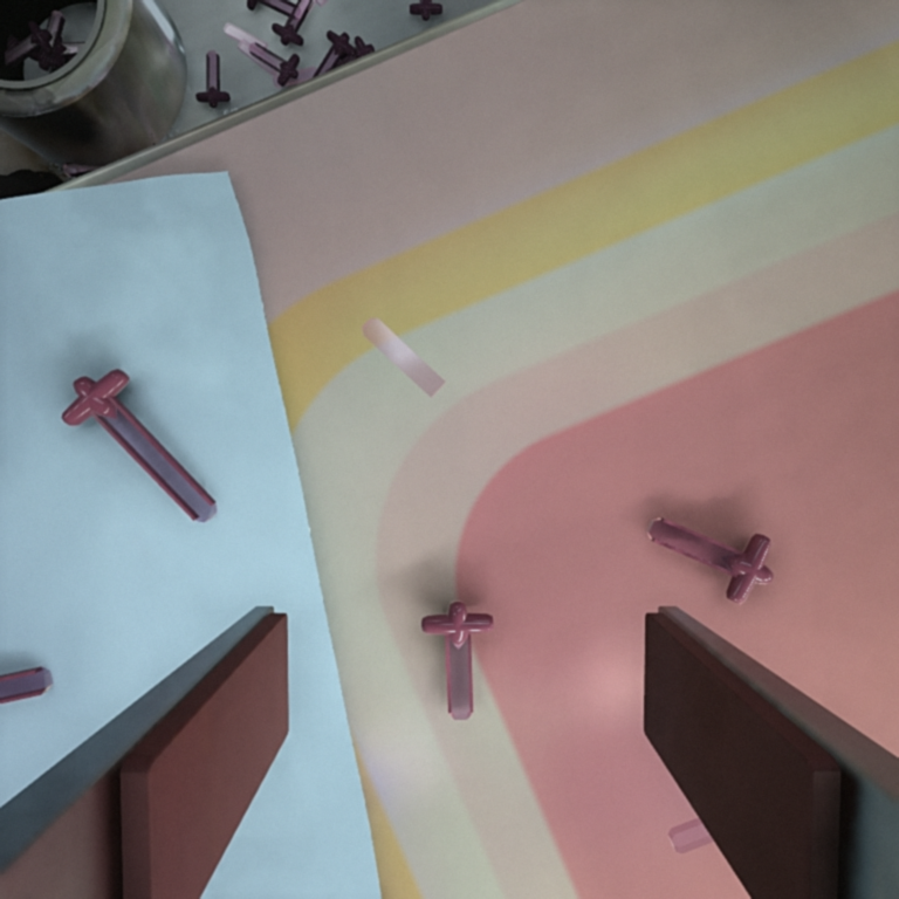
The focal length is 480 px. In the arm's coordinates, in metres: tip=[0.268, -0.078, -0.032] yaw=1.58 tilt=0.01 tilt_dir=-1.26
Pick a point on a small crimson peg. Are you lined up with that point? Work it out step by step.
Small crimson peg: at (32, 685)
Going straight down, the gripper lands at: (462, 616)
Offset right in the image ≈ -0.107 m
Offset up in the image ≈ -0.017 m
Image right, in the arm's axes = (cos(yaw), sin(yaw)) = (cos(1.58), sin(1.58)) = (-0.009, 1.000)
Image up, in the arm's axes = (-sin(yaw), cos(yaw)) = (-1.000, -0.009)
Move = offset right * image right + offset up * image up = -0.107 * (-0.009, 1.000) + (-0.017) * (-1.000, -0.009) = (0.018, -0.107) m
New position = tip + move = (0.268, -0.078) + (0.018, -0.107) = (0.286, -0.185) m
Length of the move = sqrt(0.018^2 + (-0.107)^2) = 0.109 m
Lined up (within 0.02 m)? 0.109 >= 0.02, so no
